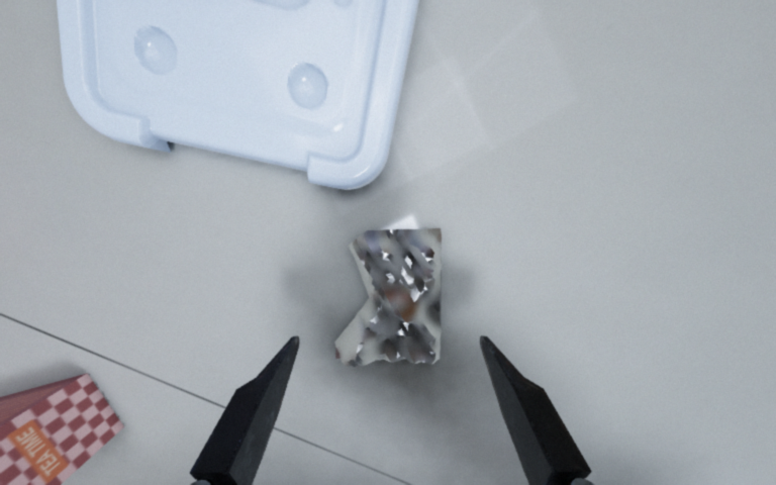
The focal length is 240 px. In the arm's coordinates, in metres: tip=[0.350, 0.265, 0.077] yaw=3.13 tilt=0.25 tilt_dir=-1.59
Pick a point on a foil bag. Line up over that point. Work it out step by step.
Foil bag: pixel (402, 324)
Going straight down, the gripper lands at: (389, 302)
Gap right in the picture: about 0.010 m
Gap up in the picture: about -0.029 m
Picture right, in the arm's axes = (cos(yaw), sin(yaw)) = (cos(3.13), sin(3.13)) = (-1.000, 0.012)
Picture up, in the arm's axes = (-sin(yaw), cos(yaw)) = (-0.012, -1.000)
Move = gap right * picture right + gap up * picture up = 0.010 * (-1.000, 0.012) + (-0.029) * (-0.012, -1.000) = (-0.010, 0.029) m
Goal = tip + move = (0.350, 0.265) + (-0.010, 0.029) = (0.340, 0.294) m
Length of the move = sqrt((-0.010)^2 + 0.029^2) = 0.031 m
Already lined up (within 0.02 m)? 0.031 >= 0.02, so no
